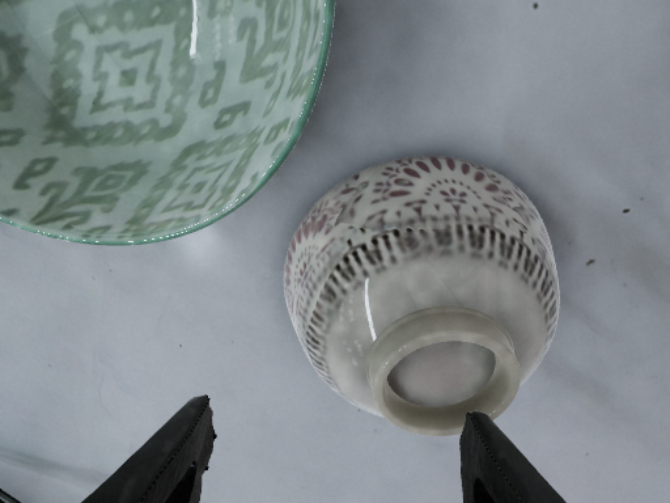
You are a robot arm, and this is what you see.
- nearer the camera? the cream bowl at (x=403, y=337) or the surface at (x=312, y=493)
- The closer one is the cream bowl at (x=403, y=337).
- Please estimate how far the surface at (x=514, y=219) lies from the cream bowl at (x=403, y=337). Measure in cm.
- They're about 5.6 centimeters apart.
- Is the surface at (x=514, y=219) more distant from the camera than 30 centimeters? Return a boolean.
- false
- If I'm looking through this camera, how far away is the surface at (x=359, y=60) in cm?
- About 13.6 centimeters from the camera.
